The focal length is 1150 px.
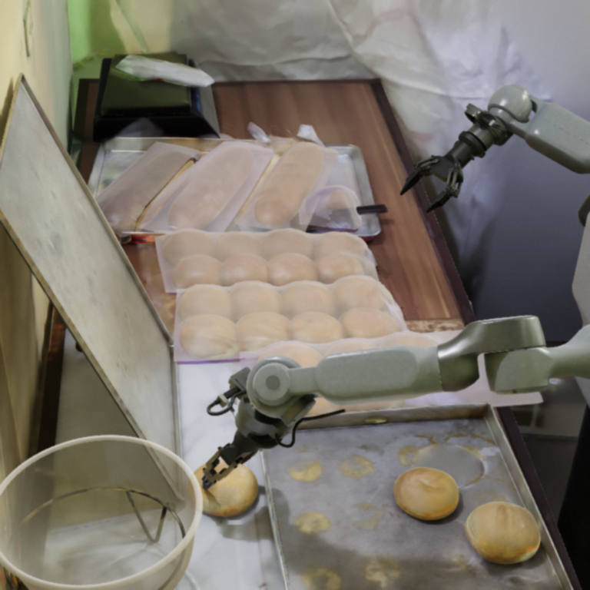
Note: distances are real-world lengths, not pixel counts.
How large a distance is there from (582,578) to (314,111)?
1.522 metres

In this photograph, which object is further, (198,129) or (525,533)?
(198,129)

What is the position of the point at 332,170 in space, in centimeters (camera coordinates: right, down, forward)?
(9.6, -32.0, 297.4)

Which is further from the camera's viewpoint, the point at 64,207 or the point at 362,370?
the point at 64,207

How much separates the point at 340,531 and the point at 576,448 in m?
0.590

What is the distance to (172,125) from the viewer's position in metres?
3.029

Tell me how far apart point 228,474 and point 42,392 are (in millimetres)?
602

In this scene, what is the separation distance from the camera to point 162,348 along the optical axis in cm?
225.3

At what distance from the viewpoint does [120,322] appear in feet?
6.669

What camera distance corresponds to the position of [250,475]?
197.7 cm

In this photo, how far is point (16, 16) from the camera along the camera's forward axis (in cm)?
204.4

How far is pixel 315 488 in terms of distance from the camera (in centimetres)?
200.6

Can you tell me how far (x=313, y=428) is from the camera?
2.137m

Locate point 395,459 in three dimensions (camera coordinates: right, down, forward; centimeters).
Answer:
(18.1, 29.7, 207.8)

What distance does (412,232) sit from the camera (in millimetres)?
2741

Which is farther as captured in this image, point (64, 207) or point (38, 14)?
point (38, 14)

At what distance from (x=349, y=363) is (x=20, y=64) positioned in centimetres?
86.5
